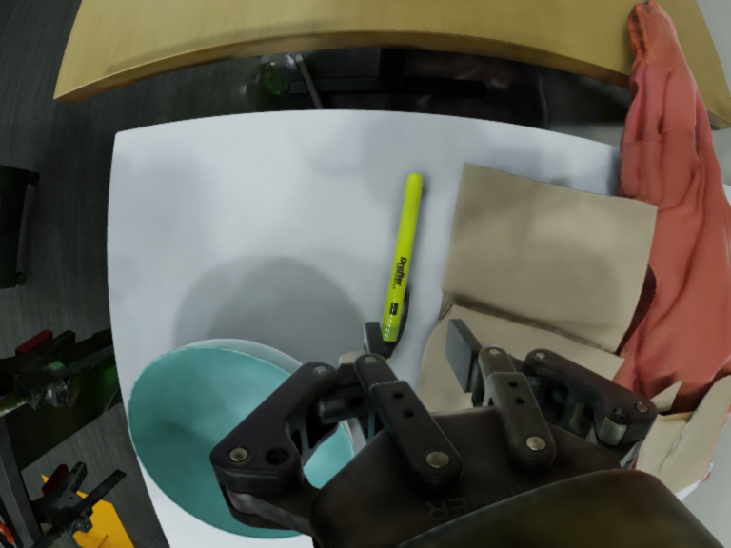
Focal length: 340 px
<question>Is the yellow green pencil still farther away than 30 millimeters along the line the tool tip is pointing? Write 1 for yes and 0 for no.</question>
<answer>1</answer>
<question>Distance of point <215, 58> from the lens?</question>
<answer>Estimated at 260 millimeters.</answer>
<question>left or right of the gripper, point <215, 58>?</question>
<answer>Point <215, 58>? left.</answer>
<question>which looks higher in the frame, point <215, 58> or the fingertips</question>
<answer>In the frame, point <215, 58> appears higher than the fingertips.</answer>
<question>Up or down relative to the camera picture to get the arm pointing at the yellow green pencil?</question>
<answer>Up, in the image.</answer>
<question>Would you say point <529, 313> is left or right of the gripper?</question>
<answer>It's right for point <529, 313>.</answer>
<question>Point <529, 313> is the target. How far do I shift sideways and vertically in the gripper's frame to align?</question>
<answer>Shift 105 millimeters right and 16 millimeters down.</answer>
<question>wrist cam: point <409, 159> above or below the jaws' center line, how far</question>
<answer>Move 96 millimeters up.</answer>
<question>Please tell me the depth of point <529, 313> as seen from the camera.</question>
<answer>Its depth is about 239 millimeters.</answer>
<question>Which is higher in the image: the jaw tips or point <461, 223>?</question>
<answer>In the image, point <461, 223> appears higher than the jaw tips.</answer>
